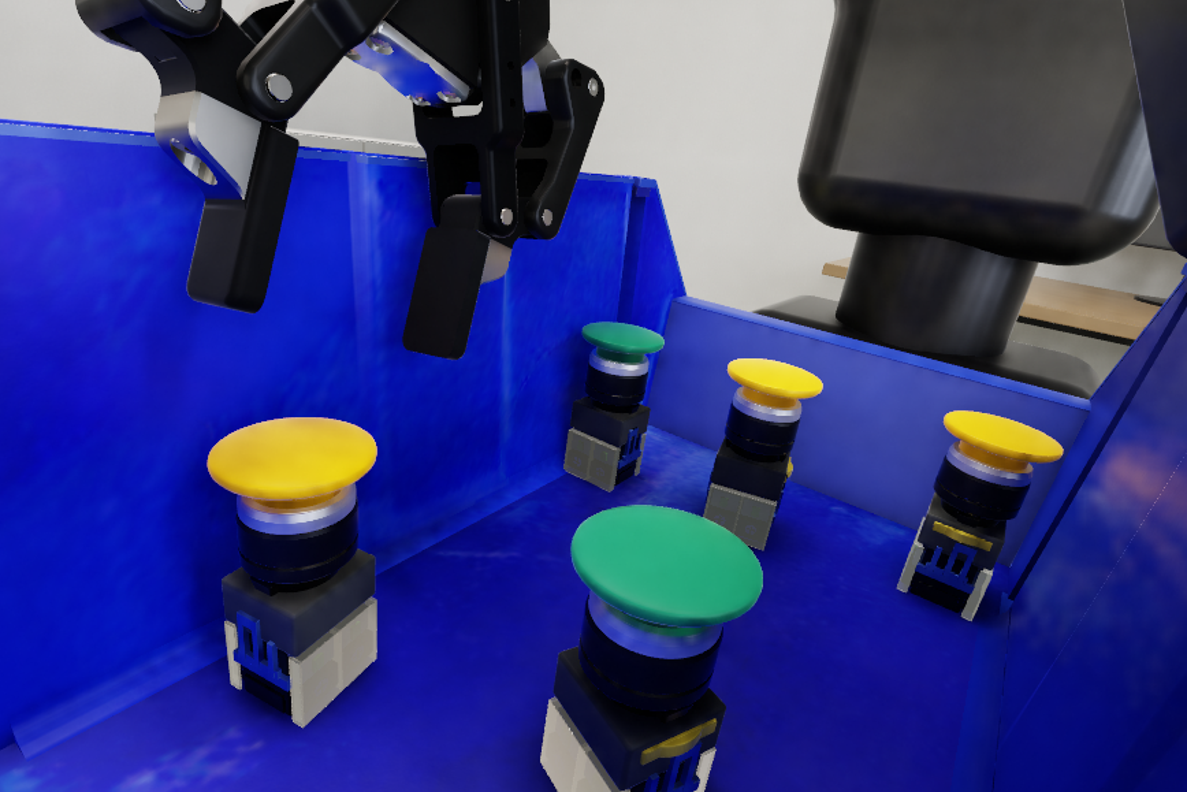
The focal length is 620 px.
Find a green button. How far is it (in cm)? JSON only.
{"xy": [639, 777], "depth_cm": 13.8}
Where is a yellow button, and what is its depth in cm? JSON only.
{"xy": [289, 558], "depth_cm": 15.3}
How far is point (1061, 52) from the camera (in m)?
0.349
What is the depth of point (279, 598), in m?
0.159
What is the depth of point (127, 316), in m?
0.152
